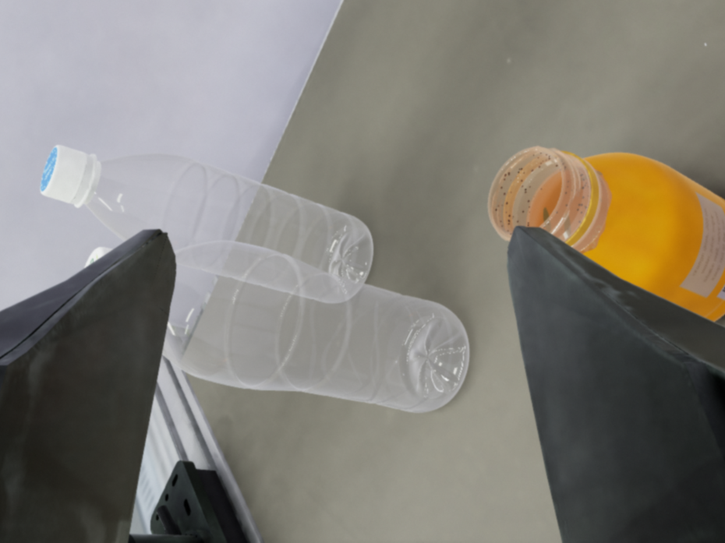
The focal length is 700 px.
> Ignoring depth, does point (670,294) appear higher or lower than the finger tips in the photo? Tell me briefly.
In the photo, point (670,294) appears lower than the finger tips.
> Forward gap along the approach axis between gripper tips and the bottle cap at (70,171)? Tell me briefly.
Approximately 16.4 cm.
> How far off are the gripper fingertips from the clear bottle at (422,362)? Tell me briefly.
Around 23.9 cm, I'd say.
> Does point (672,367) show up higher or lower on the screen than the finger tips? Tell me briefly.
In the photo, point (672,367) appears lower than the finger tips.
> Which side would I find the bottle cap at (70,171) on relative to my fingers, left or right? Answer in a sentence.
That's left.
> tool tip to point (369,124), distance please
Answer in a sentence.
Distance is 41.0 cm.
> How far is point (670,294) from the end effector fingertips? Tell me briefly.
About 17.1 cm.
